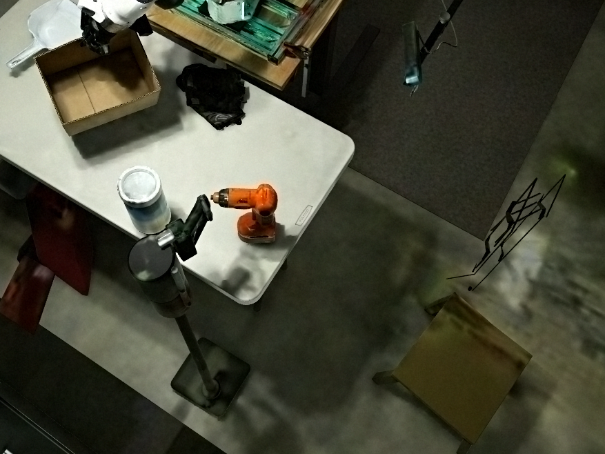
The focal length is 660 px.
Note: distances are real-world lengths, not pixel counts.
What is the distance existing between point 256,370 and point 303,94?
107.2cm

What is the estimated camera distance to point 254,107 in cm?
202.6

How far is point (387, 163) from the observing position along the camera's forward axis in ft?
9.650

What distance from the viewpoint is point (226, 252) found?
184.1cm

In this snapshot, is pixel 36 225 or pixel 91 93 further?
pixel 36 225

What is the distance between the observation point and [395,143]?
2984 millimetres

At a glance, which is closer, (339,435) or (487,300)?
(339,435)

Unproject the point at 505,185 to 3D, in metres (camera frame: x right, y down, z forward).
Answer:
(0.908, -0.187, 2.926)

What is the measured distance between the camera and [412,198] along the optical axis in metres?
2.881

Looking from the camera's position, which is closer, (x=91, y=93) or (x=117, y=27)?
(x=117, y=27)

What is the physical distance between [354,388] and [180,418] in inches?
26.14

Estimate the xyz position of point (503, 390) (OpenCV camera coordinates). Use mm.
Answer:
(703, 572, 2327)

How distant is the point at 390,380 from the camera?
7.858ft

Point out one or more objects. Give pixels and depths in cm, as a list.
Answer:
- brown box [85,105]: 191.4 cm
- orange cordless drill [260,214]: 166.3 cm
- stool [445,363]: 234.7 cm

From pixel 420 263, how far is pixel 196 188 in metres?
1.211

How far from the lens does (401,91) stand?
10.150 ft

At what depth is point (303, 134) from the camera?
1997 mm

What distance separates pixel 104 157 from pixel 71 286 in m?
0.923
